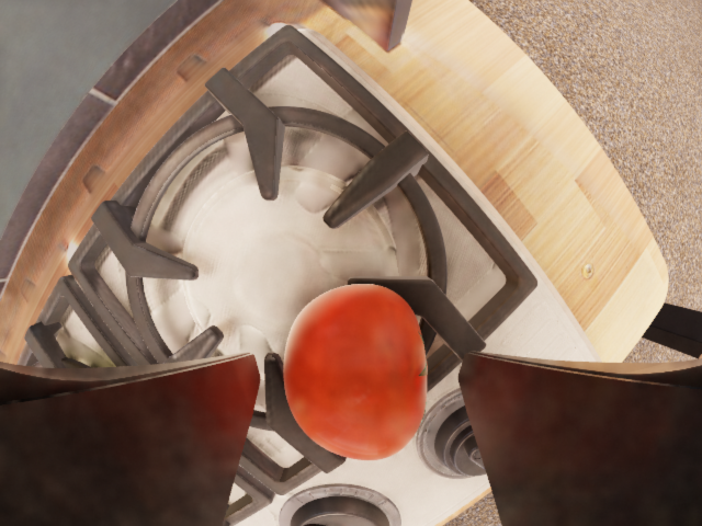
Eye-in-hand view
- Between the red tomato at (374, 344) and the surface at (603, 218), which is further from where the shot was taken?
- the surface at (603, 218)
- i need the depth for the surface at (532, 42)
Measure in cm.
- 63 centimetres
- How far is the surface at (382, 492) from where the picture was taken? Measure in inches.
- 5 inches
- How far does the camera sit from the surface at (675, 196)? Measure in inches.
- 26 inches
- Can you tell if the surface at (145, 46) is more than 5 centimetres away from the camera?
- yes
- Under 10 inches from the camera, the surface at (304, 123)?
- yes
